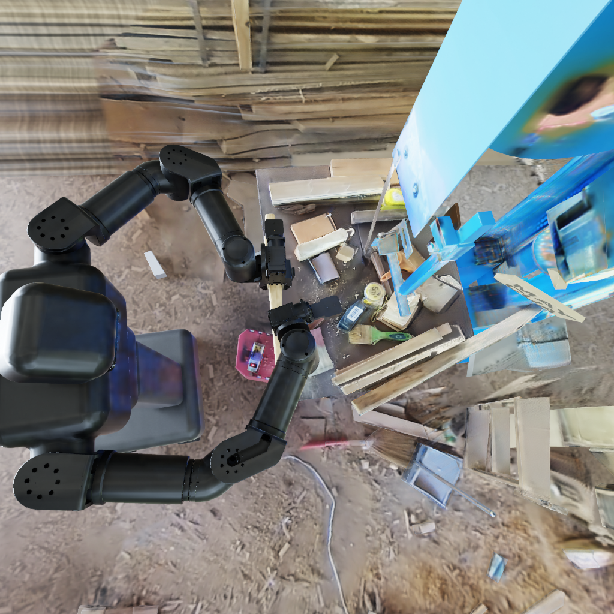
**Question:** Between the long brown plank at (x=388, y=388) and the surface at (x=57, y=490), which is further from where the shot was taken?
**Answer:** The long brown plank at (x=388, y=388), by depth.

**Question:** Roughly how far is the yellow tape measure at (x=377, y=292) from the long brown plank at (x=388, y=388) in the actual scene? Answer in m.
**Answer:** Close to 0.301 metres.

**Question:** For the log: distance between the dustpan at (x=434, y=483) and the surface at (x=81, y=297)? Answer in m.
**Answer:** Around 1.791 metres.

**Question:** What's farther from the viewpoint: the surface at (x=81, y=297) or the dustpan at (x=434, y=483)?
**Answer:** The dustpan at (x=434, y=483) is the farther one.

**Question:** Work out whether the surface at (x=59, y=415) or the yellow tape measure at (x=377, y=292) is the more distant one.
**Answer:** The yellow tape measure at (x=377, y=292) is farther.

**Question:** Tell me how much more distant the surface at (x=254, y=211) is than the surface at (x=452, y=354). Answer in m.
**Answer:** About 0.888 metres further away.

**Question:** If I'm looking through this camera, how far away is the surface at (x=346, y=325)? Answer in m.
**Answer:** Around 1.192 metres.

